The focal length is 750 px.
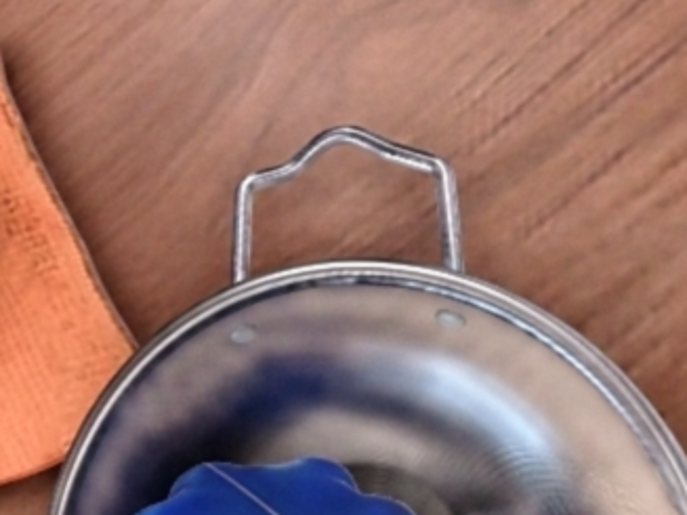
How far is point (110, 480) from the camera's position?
0.120m

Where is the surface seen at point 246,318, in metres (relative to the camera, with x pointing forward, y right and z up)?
(0.124, -0.016, -0.010)

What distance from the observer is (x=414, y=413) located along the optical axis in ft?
0.449

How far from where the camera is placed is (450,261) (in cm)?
12.1

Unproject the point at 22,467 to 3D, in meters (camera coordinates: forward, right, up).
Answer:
(0.137, -0.063, -0.041)

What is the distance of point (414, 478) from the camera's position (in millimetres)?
137

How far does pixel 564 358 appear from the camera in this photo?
11.4 cm

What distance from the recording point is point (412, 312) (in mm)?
126

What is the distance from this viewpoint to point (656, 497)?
0.359 feet

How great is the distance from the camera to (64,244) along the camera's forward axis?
5.97 inches

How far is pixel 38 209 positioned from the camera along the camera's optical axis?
155 millimetres

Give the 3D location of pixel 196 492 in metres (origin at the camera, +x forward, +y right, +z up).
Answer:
(0.115, -0.024, -0.038)
